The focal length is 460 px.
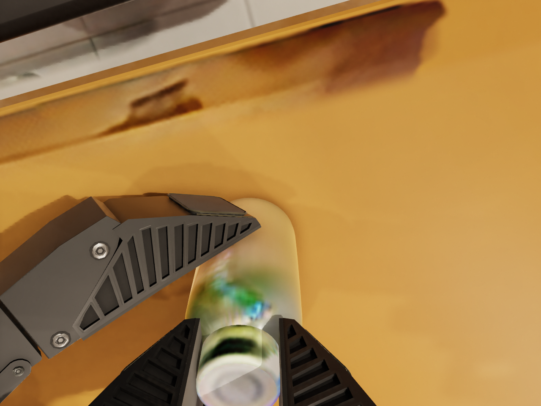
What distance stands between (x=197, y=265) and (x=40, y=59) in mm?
885

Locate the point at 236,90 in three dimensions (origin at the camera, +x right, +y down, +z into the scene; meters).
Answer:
(-0.012, -0.040, 0.160)

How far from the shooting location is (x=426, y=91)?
0.16 metres

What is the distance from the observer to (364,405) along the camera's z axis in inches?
4.06

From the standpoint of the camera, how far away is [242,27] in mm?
842

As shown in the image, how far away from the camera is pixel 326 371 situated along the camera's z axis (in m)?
0.11

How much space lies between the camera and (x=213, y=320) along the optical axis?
129 millimetres

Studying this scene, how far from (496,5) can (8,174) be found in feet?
0.60

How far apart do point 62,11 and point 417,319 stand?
529 mm

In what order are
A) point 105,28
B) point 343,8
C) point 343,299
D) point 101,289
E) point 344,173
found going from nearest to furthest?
point 101,289 → point 343,8 → point 344,173 → point 343,299 → point 105,28

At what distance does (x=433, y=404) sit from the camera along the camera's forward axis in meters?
0.24

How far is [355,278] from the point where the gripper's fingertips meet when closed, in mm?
82

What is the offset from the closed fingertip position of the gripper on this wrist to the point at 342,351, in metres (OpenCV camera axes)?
(0.044, 0.028, 0.088)

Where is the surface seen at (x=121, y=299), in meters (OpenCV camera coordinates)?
(-0.044, 0.029, 0.136)

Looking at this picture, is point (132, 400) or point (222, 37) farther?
point (222, 37)

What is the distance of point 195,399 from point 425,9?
0.14 meters

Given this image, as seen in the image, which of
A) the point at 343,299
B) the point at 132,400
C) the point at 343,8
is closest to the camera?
the point at 132,400

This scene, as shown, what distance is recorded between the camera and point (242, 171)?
0.575ft

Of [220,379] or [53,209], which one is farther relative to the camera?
[53,209]

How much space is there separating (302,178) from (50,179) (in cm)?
9.8

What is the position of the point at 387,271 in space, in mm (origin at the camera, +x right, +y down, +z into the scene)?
(51, 30, 198)

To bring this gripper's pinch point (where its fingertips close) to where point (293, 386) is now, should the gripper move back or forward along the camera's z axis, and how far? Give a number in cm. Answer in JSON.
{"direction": "back", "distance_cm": 2.5}

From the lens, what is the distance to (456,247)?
7.54 inches

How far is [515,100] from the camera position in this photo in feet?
0.53

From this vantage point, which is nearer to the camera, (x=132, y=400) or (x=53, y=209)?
(x=132, y=400)

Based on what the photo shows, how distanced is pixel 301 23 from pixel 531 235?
128 millimetres

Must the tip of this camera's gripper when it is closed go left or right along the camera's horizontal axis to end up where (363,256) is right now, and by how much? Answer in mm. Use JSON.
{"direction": "right", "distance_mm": 48}
